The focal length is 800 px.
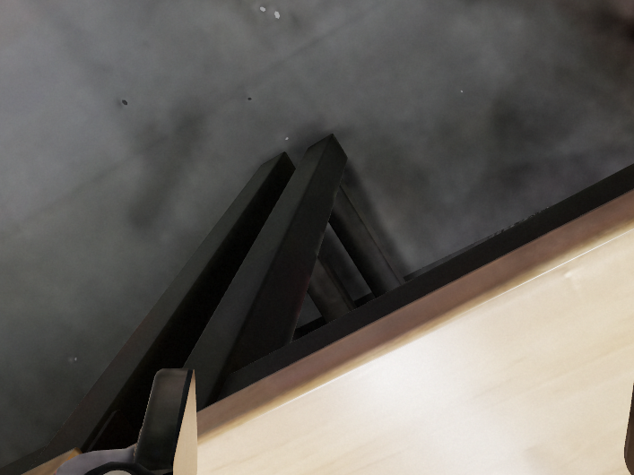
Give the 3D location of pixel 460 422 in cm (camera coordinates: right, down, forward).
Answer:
(6.5, 8.5, 36.7)

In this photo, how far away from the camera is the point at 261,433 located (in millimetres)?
380

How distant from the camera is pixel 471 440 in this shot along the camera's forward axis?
1.212 ft

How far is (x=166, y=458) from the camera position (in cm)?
11.8

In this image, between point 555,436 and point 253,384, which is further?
point 253,384

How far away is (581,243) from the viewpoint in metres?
0.343

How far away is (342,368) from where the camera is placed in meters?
0.367

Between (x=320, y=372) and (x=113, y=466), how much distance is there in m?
0.270

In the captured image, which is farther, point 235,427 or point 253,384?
point 253,384

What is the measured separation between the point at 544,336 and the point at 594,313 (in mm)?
22

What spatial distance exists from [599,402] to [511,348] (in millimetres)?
46

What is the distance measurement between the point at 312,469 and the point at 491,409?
0.295 feet

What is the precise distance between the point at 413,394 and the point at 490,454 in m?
0.046

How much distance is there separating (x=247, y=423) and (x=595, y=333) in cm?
16.3

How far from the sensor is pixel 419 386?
36.4cm

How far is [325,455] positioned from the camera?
380 millimetres

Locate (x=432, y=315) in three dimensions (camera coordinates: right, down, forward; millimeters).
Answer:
(52, 35, 363)

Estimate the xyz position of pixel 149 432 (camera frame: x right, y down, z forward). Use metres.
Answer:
(-0.027, 0.031, 0.125)

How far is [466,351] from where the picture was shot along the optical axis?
357mm

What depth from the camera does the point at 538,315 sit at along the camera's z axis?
34.8 cm
